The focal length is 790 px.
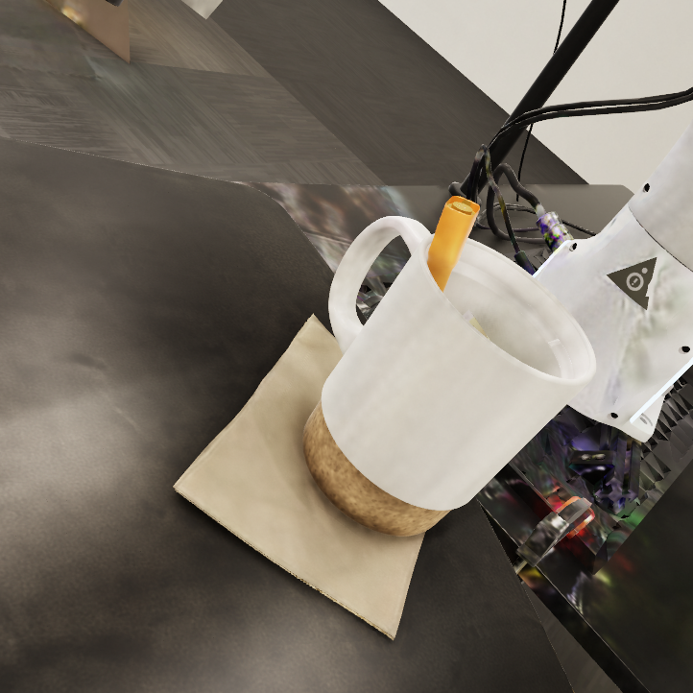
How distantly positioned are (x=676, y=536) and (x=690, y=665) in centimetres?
14.3

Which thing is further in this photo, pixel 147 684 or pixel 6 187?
pixel 6 187

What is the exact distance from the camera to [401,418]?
31.0 cm

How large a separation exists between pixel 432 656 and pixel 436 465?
0.081 m

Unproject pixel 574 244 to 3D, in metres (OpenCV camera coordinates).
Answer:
(0.194, -0.086, 0.669)

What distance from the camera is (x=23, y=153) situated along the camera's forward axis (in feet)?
1.408

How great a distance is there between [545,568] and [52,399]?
0.359 m

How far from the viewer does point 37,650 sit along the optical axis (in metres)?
0.238

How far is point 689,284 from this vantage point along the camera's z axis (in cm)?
58.5

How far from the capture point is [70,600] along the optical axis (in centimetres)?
25.6

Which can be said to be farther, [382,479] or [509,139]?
[509,139]

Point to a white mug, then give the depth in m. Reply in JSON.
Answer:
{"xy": [422, 397], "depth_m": 0.302}

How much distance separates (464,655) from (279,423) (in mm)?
130

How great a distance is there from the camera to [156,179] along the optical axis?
0.482 m

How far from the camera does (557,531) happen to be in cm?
49.2

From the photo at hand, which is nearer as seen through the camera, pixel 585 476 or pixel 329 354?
pixel 329 354

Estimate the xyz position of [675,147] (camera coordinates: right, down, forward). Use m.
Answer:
(0.248, -0.150, 0.597)

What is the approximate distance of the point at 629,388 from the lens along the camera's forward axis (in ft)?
2.080
